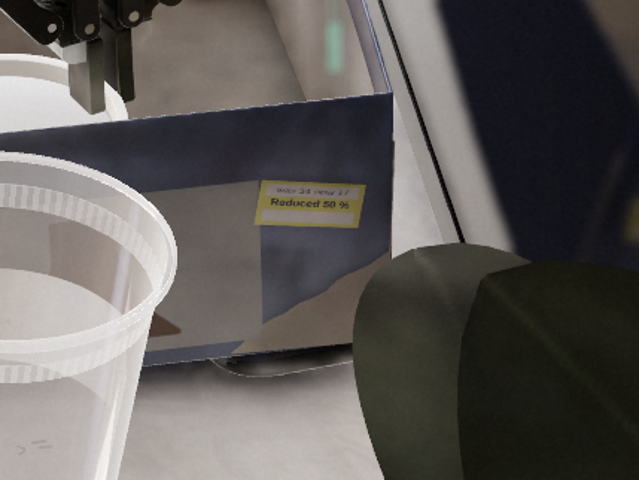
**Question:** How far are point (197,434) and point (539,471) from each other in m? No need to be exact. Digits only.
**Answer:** 0.59

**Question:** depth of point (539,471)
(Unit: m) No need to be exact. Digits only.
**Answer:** 0.47

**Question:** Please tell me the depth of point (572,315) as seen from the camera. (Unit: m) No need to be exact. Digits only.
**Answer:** 0.47

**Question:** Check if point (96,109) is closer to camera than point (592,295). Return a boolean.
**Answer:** false

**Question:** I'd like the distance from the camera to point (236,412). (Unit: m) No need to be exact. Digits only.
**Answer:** 1.07

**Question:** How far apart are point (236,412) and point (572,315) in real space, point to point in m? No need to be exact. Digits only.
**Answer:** 0.61

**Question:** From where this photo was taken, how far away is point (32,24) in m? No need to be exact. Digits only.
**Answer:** 1.11

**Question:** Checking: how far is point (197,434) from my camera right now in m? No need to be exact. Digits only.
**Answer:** 1.06

